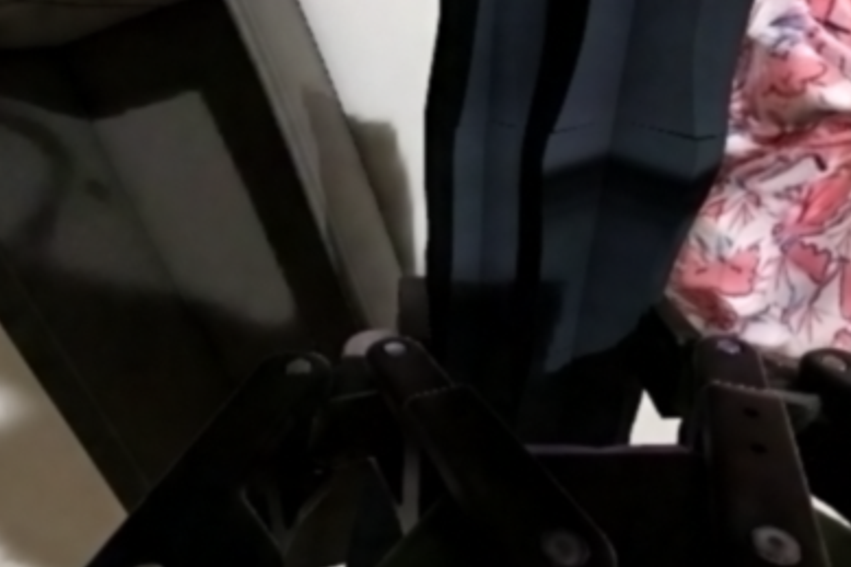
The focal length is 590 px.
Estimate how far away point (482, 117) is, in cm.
12.5
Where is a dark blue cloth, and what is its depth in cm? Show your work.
Pixel: (558, 29)
Endpoints: (433, 59), (734, 69)
Apparent size = √((734 - 433)² + (69 - 59)²) = 301 px
Physical size ≈ 6.0 cm
Depth = focal length · physical size / apparent size = 590 · 6.0 / 301 = 11.8 cm
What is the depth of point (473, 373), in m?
0.165
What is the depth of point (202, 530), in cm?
7.6
